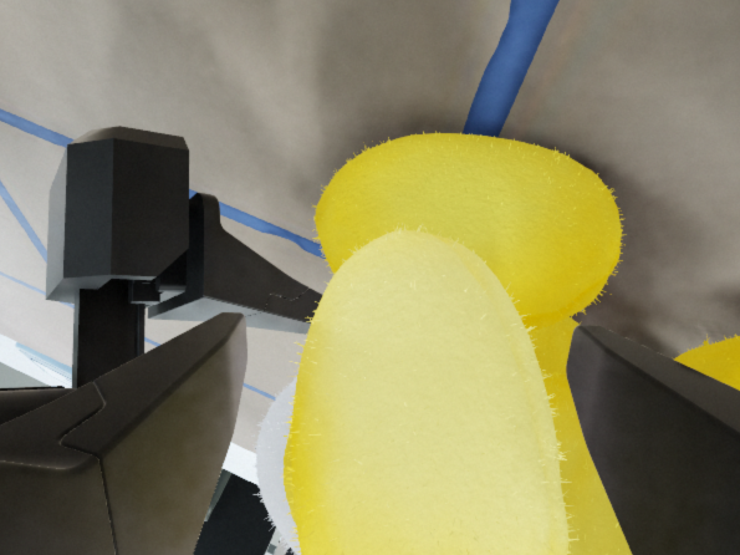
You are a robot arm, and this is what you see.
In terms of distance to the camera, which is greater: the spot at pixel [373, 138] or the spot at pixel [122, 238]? The spot at pixel [373, 138]
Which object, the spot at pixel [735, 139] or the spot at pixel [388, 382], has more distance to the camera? The spot at pixel [735, 139]
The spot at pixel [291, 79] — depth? Roughly 18.8 centimeters
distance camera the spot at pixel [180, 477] Roughly 7.9 centimeters
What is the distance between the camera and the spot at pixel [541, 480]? Roughly 8.9 centimeters
